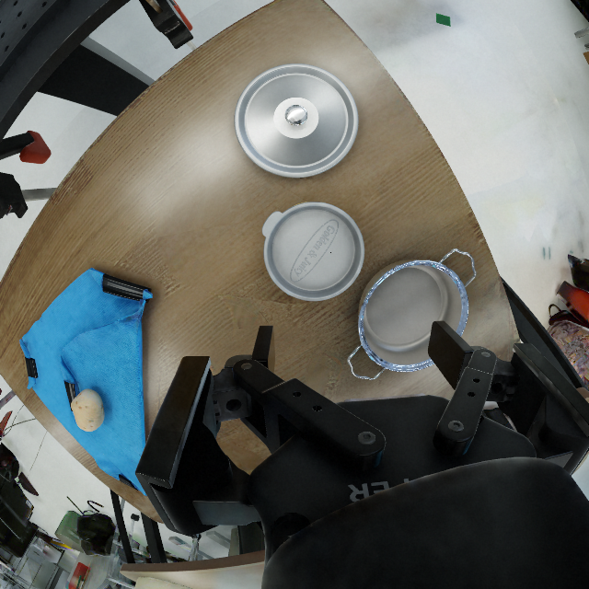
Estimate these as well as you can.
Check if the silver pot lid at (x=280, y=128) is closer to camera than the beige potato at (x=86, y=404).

yes

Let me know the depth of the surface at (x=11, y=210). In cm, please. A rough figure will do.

24 cm

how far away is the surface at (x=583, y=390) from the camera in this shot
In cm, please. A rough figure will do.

16 cm

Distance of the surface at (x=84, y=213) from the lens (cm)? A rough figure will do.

24 cm

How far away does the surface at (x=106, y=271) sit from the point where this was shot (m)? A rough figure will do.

0.25 m

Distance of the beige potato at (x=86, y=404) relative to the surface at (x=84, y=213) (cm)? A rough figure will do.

20 cm

